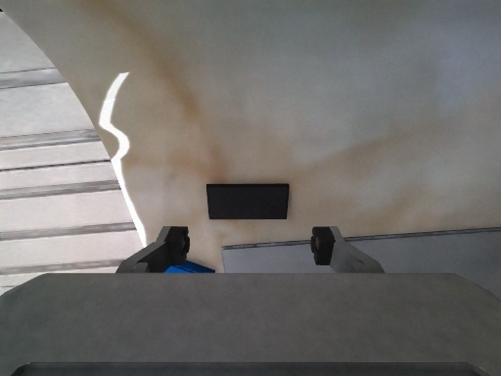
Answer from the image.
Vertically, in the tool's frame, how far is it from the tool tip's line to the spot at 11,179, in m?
up: 0.016 m
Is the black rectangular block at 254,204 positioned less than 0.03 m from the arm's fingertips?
no
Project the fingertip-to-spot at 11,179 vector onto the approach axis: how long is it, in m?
0.045 m
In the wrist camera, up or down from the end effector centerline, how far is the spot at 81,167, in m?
up: 0.026 m
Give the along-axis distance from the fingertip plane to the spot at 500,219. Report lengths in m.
0.049 m
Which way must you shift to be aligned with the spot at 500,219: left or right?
right
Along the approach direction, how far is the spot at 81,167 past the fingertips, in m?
0.046 m
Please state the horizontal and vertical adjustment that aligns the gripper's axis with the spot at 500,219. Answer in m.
right: 0.213 m, then down: 0.024 m
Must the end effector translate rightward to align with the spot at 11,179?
no
